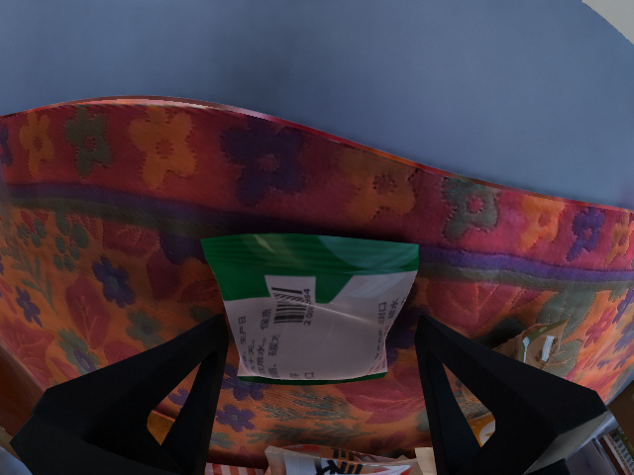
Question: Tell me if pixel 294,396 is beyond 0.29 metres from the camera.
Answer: No

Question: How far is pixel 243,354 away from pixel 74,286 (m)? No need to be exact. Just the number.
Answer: 0.11

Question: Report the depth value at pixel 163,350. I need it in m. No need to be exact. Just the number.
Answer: 0.07

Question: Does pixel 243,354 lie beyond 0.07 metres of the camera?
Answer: Yes

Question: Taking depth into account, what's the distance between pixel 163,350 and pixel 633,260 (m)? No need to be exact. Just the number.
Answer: 0.25

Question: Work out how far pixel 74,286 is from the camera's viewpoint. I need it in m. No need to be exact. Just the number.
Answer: 0.12

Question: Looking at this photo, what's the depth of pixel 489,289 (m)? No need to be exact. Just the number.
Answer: 0.12

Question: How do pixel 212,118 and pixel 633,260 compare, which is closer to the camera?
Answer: pixel 212,118

